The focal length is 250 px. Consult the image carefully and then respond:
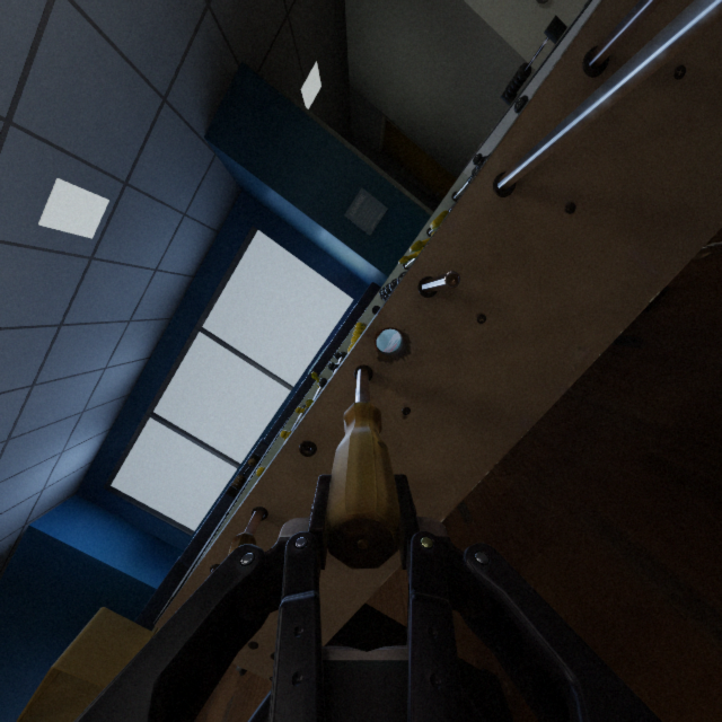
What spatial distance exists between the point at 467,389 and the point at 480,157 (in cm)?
72.7

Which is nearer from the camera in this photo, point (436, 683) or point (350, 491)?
point (436, 683)

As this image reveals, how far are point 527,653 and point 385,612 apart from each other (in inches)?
59.61

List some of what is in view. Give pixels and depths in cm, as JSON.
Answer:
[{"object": "foosball rod", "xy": [364, 542], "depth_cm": 10.7}]

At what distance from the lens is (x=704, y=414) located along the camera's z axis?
65.0cm

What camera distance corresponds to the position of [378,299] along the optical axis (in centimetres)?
102.7

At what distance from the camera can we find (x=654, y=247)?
0.326 metres

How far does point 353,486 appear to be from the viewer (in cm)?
11.7

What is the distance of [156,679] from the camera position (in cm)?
6.2

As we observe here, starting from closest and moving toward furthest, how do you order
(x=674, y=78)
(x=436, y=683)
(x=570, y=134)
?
1. (x=436, y=683)
2. (x=570, y=134)
3. (x=674, y=78)

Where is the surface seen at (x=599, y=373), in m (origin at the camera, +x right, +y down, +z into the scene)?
(0.904, 0.049, 0.953)

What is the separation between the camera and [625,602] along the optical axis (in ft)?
1.896

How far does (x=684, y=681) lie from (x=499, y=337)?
29.67 inches

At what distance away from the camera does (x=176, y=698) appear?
72 mm

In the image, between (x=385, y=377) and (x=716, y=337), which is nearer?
(x=385, y=377)

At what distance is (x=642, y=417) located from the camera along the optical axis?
0.758 m

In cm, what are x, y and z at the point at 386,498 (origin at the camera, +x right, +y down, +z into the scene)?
(1.2, 6.3, 11.5)

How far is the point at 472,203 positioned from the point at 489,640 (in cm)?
38.5
